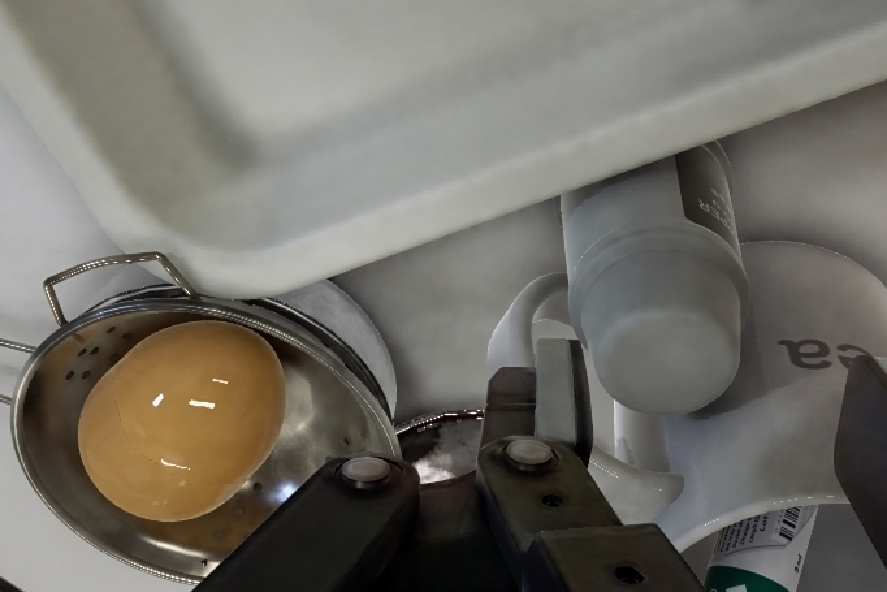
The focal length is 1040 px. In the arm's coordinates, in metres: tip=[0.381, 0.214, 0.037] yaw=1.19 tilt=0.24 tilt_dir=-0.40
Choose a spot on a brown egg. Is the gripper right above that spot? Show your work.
Brown egg: at (151, 462)
Spot straight below the gripper: (676, 232)
Offset right in the image ≈ -0.117 m
Offset up in the image ≈ -0.072 m
Image right, in the arm's axes = (cos(yaw), sin(yaw)) = (cos(1.19), sin(1.19)) = (0.372, 0.928)
Image up, in the arm's axes = (-sin(yaw), cos(yaw)) = (-0.928, 0.372)
Move = offset right × image right + offset up × image up = -0.117 × (0.372, 0.928) + (-0.072) × (-0.928, 0.372) = (0.023, -0.135) m
Goal = tip + move = (0.381, 0.214) + (0.023, -0.135) = (0.404, 0.079) m
Length of the move = √(0.023² + (-0.135)²) = 0.137 m
Lined up (within 0.02 m)? 0.137 ≥ 0.02, so no
